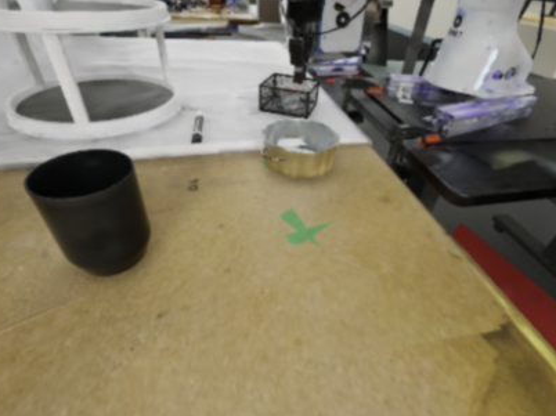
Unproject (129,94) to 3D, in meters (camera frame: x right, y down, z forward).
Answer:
(-0.315, -0.242, 0.652)

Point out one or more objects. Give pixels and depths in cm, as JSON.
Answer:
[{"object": "black mesh box", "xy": [309, 94], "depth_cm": 60.8}, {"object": "silver bowl", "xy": [303, 159], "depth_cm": 43.3}, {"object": "black cup", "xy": [98, 224], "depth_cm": 26.4}]

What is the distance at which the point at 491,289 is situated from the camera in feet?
1.042

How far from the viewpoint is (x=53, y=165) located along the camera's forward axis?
28.7cm

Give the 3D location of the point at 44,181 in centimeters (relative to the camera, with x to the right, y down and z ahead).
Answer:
(-21.0, -2.4, 28.2)

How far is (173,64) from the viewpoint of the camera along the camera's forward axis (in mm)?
914

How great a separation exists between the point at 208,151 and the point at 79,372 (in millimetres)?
343

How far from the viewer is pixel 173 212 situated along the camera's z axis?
0.394m

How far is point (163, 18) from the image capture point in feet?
1.710

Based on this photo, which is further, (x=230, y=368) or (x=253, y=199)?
(x=253, y=199)

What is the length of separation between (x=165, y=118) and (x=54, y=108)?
20.0cm

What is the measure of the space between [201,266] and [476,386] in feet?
0.881

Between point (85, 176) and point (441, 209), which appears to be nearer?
point (85, 176)

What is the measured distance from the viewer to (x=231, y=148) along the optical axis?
1.682ft

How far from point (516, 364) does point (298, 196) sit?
28.9 centimetres

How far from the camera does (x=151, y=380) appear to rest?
241 mm

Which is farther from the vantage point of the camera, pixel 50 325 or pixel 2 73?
pixel 2 73

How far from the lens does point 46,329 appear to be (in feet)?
0.887
